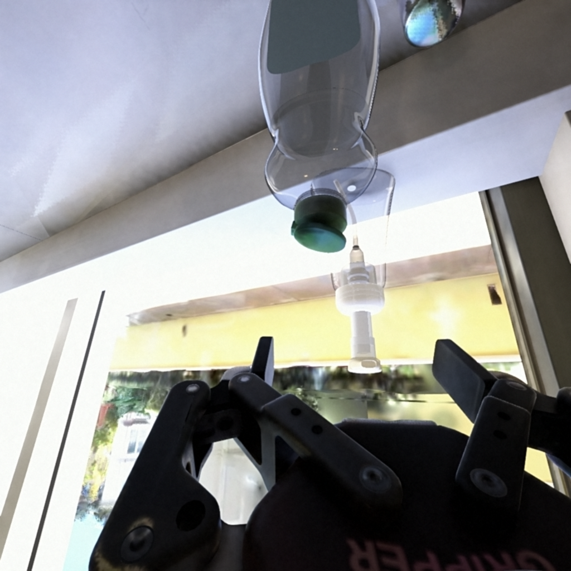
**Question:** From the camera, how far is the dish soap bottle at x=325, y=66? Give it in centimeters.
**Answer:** 16.6

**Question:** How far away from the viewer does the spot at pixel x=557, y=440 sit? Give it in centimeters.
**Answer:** 9.8

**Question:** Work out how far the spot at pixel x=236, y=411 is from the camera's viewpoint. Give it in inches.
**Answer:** 4.1

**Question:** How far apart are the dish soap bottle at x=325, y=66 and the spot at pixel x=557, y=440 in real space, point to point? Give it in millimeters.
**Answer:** 206

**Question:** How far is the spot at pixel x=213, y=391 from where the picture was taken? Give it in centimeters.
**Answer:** 11.0

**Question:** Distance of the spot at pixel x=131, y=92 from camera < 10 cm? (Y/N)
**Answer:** N.

